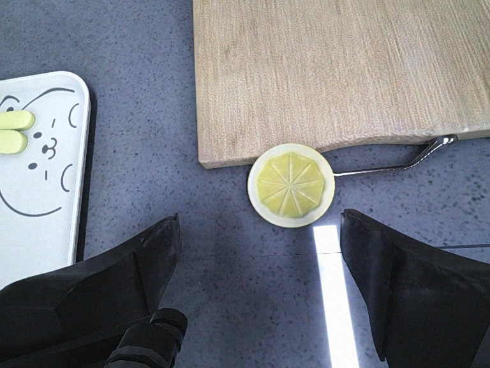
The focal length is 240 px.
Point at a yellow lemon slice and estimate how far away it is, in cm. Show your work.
Location: (309, 188)
Opposite edges: (247, 185), (334, 185)
Size in pixels = 334 - 247 = 87 px
Actual size ~ 5.8 cm
Distance = focal length * actual size / size in pixels = 240 * 5.8 / 87 = 16.0 cm
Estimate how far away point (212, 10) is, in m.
0.200
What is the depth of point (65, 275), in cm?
5.7
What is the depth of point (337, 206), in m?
0.165
